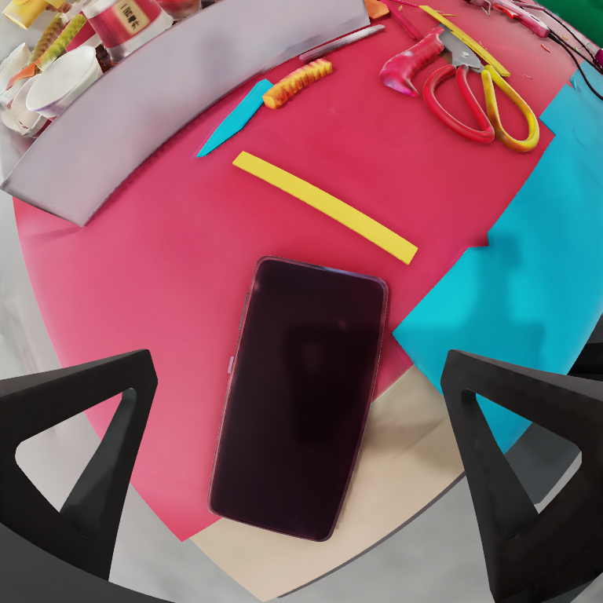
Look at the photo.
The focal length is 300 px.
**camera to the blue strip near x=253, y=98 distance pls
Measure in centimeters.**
Looks like 21 cm.

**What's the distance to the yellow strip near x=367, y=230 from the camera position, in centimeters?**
The depth is 18 cm.

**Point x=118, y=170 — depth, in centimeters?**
Approximately 19 cm.

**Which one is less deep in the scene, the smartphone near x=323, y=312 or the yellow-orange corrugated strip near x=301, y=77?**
The smartphone is closest.

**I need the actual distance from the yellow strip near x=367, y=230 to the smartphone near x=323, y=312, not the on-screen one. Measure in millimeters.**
The distance is about 58 mm.

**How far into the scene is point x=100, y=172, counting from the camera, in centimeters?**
Close to 18 cm.

